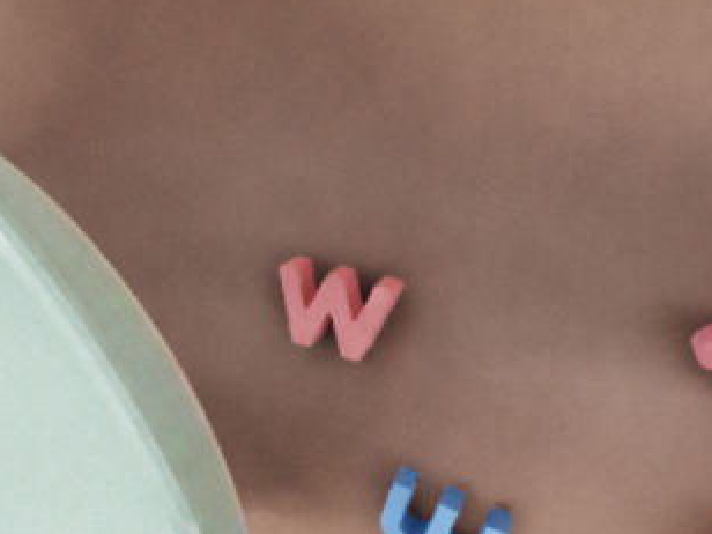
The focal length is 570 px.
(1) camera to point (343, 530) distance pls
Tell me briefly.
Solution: Looks like 8.2 in.
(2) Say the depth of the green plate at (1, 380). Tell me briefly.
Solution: Roughly 4.3 in.
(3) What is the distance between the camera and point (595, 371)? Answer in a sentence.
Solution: The depth is 6.5 in.
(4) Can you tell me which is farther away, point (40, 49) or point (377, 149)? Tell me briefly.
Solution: Point (40, 49), I'd say.
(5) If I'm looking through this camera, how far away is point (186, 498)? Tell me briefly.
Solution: Approximately 2.5 in.
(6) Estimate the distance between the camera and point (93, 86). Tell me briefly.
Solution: Roughly 7.7 in.
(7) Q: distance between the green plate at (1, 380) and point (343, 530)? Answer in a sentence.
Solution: The distance is about 5.6 in.
